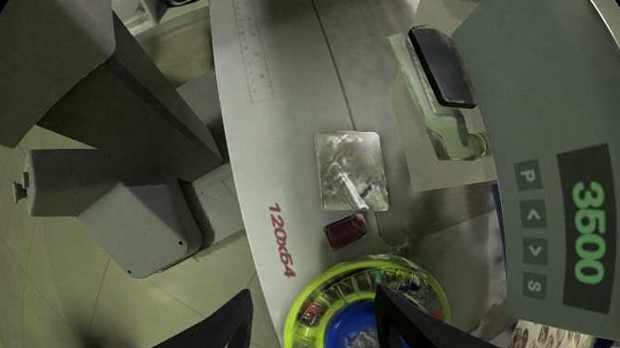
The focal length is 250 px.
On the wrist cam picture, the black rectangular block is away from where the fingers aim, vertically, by nine centimetres up.
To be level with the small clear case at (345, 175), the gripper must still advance ten centimetres.
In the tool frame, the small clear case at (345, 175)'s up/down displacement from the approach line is three centimetres up.
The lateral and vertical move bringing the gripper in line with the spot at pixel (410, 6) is twelve centimetres right and twenty-two centimetres up.
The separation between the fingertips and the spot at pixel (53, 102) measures twenty-six centimetres.
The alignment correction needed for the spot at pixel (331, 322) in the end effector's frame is one centimetre right and seven centimetres down.
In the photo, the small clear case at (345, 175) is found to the right of the gripper.
